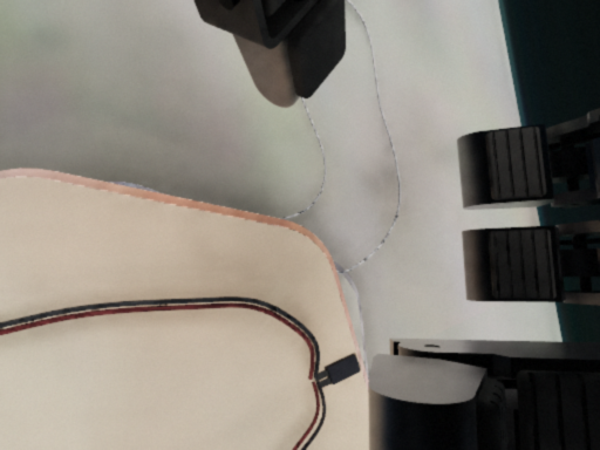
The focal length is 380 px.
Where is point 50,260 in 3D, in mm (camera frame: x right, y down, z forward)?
(-88, 13, 135)

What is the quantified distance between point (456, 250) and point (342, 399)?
11.9 cm

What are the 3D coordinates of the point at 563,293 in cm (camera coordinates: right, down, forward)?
(7.9, 2.1, 11.6)

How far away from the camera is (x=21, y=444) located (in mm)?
137

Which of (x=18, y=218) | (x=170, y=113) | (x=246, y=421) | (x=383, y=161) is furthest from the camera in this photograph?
(x=383, y=161)

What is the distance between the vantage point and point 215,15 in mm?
77

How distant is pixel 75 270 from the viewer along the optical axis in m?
0.138

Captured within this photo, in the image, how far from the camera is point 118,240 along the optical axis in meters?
0.141

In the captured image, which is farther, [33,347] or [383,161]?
[383,161]

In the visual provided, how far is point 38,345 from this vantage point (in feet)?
0.446

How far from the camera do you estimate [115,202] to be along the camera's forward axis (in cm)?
14.0

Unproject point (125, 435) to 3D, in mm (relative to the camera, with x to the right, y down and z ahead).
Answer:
(-67, 81, 147)

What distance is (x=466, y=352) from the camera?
0.067 metres

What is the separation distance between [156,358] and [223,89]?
0.415 ft

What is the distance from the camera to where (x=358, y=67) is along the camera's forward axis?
209 mm

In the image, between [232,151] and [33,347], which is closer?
[33,347]

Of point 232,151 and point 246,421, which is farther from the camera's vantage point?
point 232,151

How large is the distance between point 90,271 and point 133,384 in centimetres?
4.7

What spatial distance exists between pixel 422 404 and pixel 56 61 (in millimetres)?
196

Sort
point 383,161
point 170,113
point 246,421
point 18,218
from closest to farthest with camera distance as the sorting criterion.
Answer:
point 18,218, point 246,421, point 170,113, point 383,161

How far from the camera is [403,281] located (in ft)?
0.747

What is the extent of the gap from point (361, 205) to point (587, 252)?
0.378 ft

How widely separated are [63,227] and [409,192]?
6.83 inches
